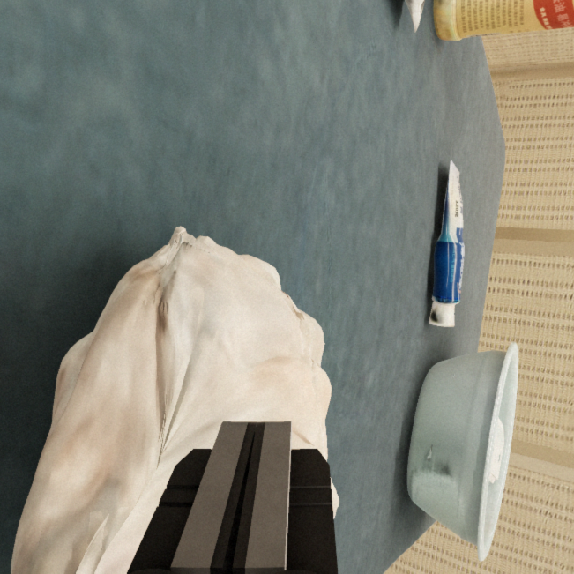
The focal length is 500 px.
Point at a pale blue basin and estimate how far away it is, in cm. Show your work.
Location: (439, 422)
Edge pixels: (448, 529), (473, 352)
Size in pixels = sqrt((473 - 448)^2 + (529 - 352)^2) = 179 px
True size: about 20.4 cm
Distance from the camera = focal length * true size / size in pixels = 500 * 20.4 / 179 = 57.0 cm
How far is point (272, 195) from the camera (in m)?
0.277
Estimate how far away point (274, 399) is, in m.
0.138
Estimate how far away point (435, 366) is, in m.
0.638
